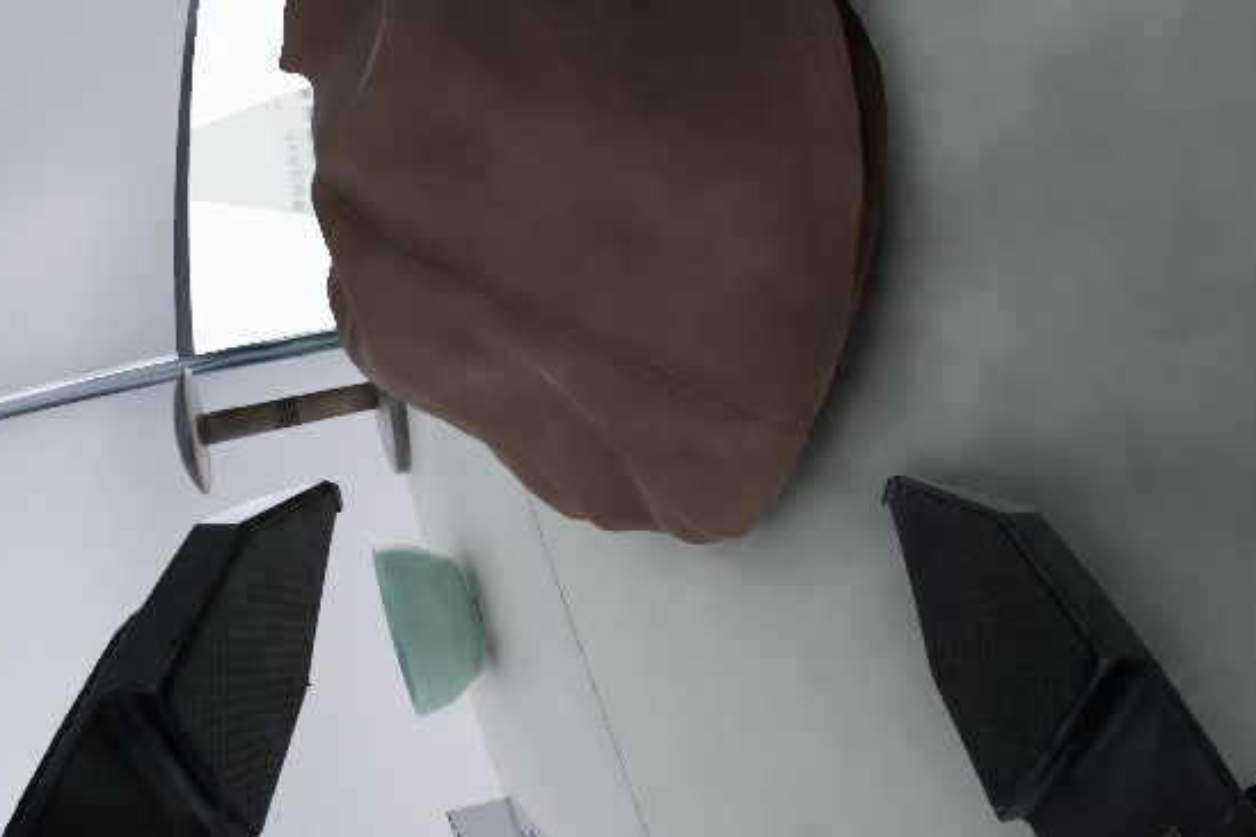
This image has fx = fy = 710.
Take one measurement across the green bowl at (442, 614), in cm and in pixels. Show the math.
Physical size ≈ 11.5 cm
Edge pixels: (412, 544), (457, 701)
Size in pixels = sqrt((457 - 412)^2 + (701 - 544)^2) = 163 px
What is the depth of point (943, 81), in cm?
8.3
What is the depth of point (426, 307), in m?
0.142
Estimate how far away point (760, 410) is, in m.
0.105
